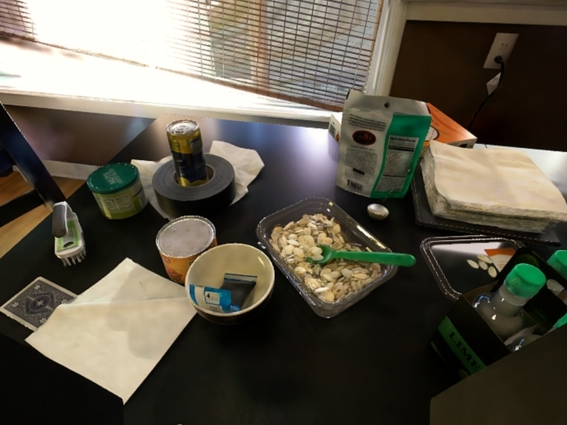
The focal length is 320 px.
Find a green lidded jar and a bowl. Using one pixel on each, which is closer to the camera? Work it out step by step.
Green lidded jar: pixel (122, 200), depth ~ 56.4 cm
Bowl: pixel (236, 256), depth ~ 46.4 cm
Compare the depths: 46.4 < 56.4
Closer: bowl
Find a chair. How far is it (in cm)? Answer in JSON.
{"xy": [35, 175], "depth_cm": 87.6}
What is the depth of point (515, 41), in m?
1.095
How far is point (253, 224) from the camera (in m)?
0.580
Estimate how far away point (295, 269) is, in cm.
44.5
